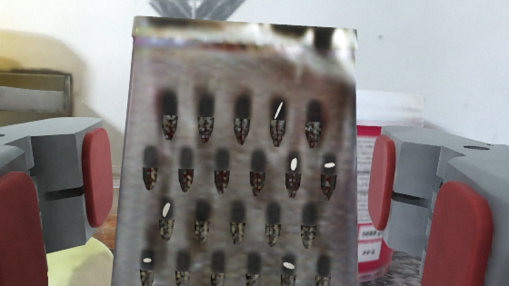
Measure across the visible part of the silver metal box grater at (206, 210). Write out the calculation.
True size ≈ 7.0 cm
Endpoints: (117, 210), (357, 210)
Size in pixels = 357 - 117 = 240 px
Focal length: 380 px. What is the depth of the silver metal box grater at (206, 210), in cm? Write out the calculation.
Depth = focal length · true size / size in pixels = 380 · 7.0 / 240 = 11.1 cm
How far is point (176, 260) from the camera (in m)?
0.11
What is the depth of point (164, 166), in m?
0.11
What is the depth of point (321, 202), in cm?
11.0
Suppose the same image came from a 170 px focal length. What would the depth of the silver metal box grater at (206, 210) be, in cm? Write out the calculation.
Depth = focal length · true size / size in pixels = 170 · 7.0 / 240 = 5.0 cm
